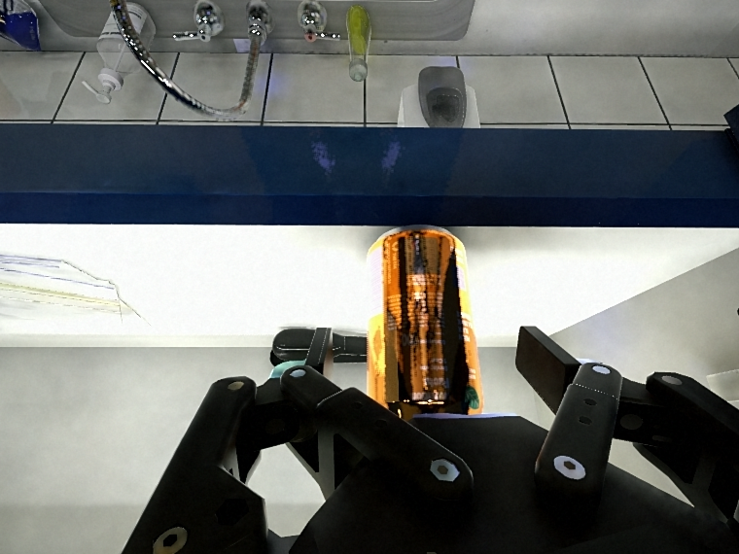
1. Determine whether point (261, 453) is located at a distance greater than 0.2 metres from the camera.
no
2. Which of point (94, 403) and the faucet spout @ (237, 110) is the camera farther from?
The faucet spout @ (237, 110) is the more distant one.
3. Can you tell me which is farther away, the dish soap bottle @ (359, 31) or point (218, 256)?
That's the dish soap bottle @ (359, 31).
